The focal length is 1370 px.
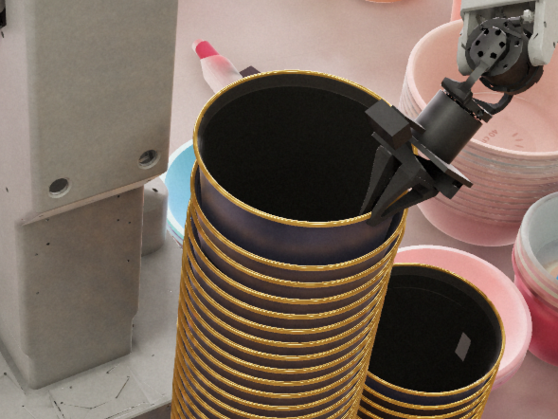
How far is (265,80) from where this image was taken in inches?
61.45

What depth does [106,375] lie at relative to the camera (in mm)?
2019

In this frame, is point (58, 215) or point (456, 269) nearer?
point (58, 215)

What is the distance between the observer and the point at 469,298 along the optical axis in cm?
201.6

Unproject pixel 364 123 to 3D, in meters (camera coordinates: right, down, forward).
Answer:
(0.098, -0.099, 1.577)

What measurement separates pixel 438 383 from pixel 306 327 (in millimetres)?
663

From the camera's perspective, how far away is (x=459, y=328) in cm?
205.5

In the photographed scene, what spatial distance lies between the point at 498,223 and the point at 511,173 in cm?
12.2

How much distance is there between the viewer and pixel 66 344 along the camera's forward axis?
1957mm

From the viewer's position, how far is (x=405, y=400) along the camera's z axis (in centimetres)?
188.0

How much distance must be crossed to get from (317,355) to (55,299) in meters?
0.476

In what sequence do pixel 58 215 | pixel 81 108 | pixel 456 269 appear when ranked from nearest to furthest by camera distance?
pixel 81 108, pixel 58 215, pixel 456 269

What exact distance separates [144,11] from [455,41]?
1.232 m

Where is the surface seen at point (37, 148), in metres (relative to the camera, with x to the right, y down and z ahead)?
(-0.278, -0.070, 1.578)

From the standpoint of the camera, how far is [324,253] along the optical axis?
4.755ft

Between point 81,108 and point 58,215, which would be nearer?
point 81,108

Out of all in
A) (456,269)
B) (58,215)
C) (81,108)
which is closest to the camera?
(81,108)

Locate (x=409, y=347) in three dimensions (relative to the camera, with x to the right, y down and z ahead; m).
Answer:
(0.204, 0.215, 2.125)

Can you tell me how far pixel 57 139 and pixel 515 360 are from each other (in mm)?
983

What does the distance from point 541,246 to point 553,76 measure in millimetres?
395

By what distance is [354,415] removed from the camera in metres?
1.766

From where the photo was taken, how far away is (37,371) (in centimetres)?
196.2
